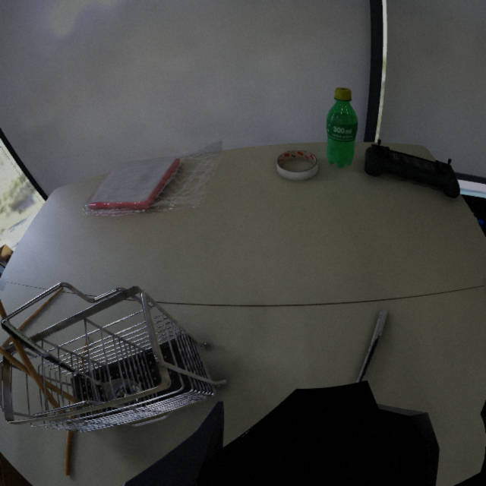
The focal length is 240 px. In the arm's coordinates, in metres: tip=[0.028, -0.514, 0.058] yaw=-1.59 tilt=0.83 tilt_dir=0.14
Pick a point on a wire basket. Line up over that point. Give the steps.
Wire basket: at (160, 371)
Where the gripper would land: (272, 405)
Error right in the image ~ -0.058 m
Error up in the image ~ 0.020 m
Image right, in the arm's axes = (cos(yaw), sin(yaw)) = (cos(-1.59), sin(-1.59)) = (-0.019, -1.000)
Image up, in the arm's axes = (-sin(yaw), cos(yaw)) = (1.000, -0.019)
Move = error right * image right + error up * image up = -0.058 * (-0.019, -1.000) + 0.020 * (1.000, -0.019) = (0.021, 0.058) m
Target = tip + move = (0.028, -0.514) + (0.021, 0.058) = (0.049, -0.456) m
Length of the move = sqrt(0.021**2 + 0.058**2) = 0.062 m
Already lined up (within 0.02 m)? 0.062 >= 0.02, so no
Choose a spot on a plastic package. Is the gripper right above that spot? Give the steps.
Plastic package: at (174, 190)
Where the gripper would land: (272, 405)
Error right in the image ~ -0.174 m
Error up in the image ~ 0.384 m
Image right, in the arm's axes = (cos(yaw), sin(yaw)) = (cos(-1.59), sin(-1.59)) = (-0.019, -1.000)
Image up, in the arm's axes = (-sin(yaw), cos(yaw)) = (1.000, -0.019)
Move = error right * image right + error up * image up = -0.174 * (-0.019, -1.000) + 0.384 * (1.000, -0.019) = (0.387, 0.167) m
Target = tip + move = (0.028, -0.514) + (0.387, 0.167) = (0.415, -0.347) m
Length of the move = sqrt(0.387**2 + 0.167**2) = 0.421 m
Lined up (within 0.02 m)? 0.421 >= 0.02, so no
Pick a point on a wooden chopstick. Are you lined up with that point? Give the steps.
Wooden chopstick: at (69, 437)
Where the gripper would land: (272, 405)
Error right in the image ~ -0.286 m
Error up in the image ~ -0.095 m
Image right, in the arm's axes = (cos(yaw), sin(yaw)) = (cos(-1.59), sin(-1.59)) = (-0.019, -1.000)
Image up, in the arm's axes = (-sin(yaw), cos(yaw)) = (1.000, -0.019)
Move = error right * image right + error up * image up = -0.286 * (-0.019, -1.000) + (-0.095) * (1.000, -0.019) = (-0.090, 0.288) m
Target = tip + move = (0.028, -0.514) + (-0.090, 0.288) = (-0.062, -0.226) m
Length of the move = sqrt((-0.090)**2 + 0.288**2) = 0.302 m
Lined up (within 0.02 m)? 0.302 >= 0.02, so no
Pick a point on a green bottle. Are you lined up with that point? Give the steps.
Green bottle: at (348, 121)
Where the gripper would land: (272, 405)
Error right in the image ~ 0.176 m
Error up in the image ~ 0.391 m
Image right, in the arm's axes = (cos(yaw), sin(yaw)) = (cos(-1.59), sin(-1.59)) = (-0.019, -1.000)
Image up, in the arm's axes = (-sin(yaw), cos(yaw)) = (1.000, -0.019)
Move = error right * image right + error up * image up = 0.176 * (-0.019, -1.000) + 0.391 * (1.000, -0.019) = (0.388, -0.183) m
Target = tip + move = (0.028, -0.514) + (0.388, -0.183) = (0.416, -0.697) m
Length of the move = sqrt(0.388**2 + (-0.183)**2) = 0.429 m
Lined up (within 0.02 m)? 0.429 >= 0.02, so no
